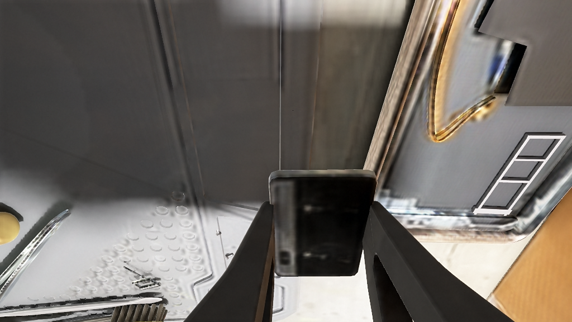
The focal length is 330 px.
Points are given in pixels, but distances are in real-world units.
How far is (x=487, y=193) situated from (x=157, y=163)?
131mm

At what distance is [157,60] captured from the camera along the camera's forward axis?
0.10 meters

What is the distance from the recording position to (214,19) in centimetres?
9.3

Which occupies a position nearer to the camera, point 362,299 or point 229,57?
point 229,57

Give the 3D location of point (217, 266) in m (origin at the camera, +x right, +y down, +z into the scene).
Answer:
(-0.034, 0.052, 0.165)

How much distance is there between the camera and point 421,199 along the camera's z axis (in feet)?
0.46

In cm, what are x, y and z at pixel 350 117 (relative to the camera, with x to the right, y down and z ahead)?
(2.3, -1.5, 11.7)

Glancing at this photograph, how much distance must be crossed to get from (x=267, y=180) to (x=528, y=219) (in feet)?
0.37

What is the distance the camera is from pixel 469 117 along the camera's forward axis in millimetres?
111

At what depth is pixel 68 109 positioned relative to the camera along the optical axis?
0.11m

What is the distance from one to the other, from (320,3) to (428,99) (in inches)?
1.85

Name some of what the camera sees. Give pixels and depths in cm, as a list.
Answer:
- small metal bracket (142, 288): 17.1 cm
- silver steel tweezers (46, 236): 13.3 cm

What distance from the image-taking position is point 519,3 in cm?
8.8

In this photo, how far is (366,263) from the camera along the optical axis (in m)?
0.10

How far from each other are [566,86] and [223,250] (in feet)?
0.47

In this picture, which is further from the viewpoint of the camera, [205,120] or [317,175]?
[205,120]

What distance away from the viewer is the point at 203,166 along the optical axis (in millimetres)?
126
